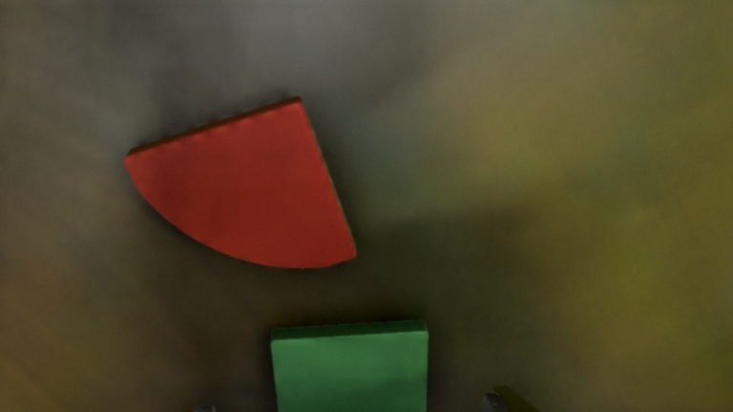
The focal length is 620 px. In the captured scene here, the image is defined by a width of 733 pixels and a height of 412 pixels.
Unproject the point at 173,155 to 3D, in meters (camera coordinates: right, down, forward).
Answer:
(-0.025, -0.007, 0.081)

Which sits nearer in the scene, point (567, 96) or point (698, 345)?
point (567, 96)

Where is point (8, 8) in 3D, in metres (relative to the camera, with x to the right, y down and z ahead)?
(-0.043, -0.024, 0.075)

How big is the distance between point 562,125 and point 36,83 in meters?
0.070

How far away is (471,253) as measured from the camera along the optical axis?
96 millimetres

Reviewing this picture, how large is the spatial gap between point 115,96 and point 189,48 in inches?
0.47

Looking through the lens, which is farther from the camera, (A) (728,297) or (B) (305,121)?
(A) (728,297)

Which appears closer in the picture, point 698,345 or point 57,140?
point 57,140

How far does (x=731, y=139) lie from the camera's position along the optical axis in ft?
0.295

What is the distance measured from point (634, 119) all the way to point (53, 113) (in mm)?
79

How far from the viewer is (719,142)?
90 mm

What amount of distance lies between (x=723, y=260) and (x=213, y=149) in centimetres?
8.1

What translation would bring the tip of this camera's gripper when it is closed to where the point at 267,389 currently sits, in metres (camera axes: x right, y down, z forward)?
(-0.014, -0.004, 0.009)

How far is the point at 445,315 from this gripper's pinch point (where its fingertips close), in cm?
2.4

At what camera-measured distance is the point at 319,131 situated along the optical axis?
0.279 feet

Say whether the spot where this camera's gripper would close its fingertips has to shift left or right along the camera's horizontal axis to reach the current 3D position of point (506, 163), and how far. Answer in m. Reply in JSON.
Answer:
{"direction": "right", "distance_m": 0.023}

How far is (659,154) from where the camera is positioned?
0.090 metres

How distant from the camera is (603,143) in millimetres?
89

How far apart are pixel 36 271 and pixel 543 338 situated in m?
0.081

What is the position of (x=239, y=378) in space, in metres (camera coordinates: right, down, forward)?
(-0.021, 0.029, 0.104)

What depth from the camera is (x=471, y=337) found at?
103 mm

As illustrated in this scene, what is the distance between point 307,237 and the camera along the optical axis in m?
0.088

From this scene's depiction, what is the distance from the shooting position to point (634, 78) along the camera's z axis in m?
0.085
